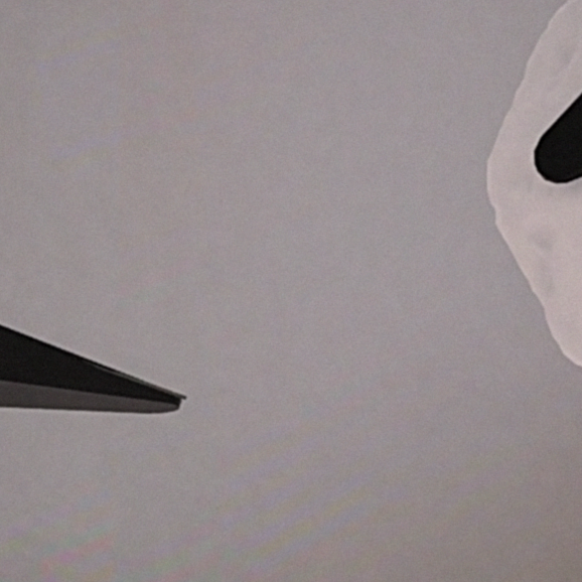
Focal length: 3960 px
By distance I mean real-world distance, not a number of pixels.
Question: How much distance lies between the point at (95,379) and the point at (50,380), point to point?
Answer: 0.7 cm

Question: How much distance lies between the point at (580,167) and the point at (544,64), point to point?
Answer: 2.6 cm

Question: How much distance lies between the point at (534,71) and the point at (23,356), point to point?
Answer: 9.9 cm

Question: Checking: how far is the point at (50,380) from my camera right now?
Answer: 51.5 cm

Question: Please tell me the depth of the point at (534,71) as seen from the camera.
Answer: 57.1 cm

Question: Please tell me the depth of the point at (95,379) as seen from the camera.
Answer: 51.9 cm

